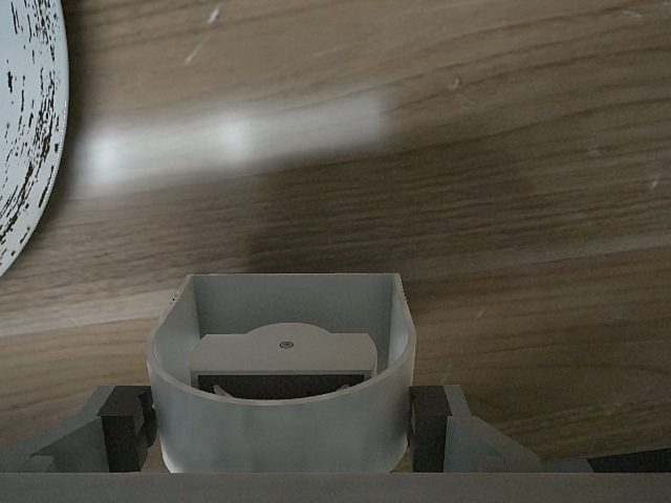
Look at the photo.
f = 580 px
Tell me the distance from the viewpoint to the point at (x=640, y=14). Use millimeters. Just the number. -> 217
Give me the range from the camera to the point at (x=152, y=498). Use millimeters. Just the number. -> 109
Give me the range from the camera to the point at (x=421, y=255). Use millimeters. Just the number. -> 249
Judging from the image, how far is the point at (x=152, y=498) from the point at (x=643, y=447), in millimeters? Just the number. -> 261
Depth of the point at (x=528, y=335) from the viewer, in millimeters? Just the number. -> 264
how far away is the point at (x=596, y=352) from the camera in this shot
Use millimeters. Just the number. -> 267
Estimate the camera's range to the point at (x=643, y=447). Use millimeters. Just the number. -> 286
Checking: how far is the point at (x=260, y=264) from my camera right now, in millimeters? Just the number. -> 249
